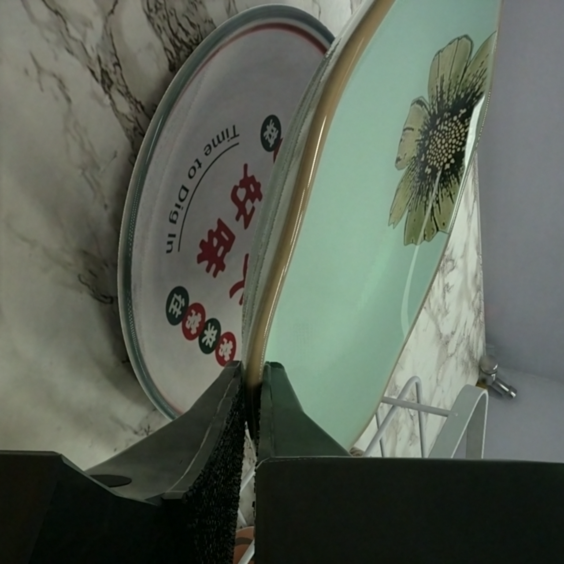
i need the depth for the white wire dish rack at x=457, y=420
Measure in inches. 11.2 inches.
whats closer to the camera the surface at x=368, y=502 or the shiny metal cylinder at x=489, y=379 The surface at x=368, y=502.
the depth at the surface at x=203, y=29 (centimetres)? 23.6 centimetres.
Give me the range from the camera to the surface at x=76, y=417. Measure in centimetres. 22.7 centimetres.
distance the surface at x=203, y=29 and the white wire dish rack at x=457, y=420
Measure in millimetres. 217 millimetres.
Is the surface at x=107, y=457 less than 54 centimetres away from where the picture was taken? Yes.
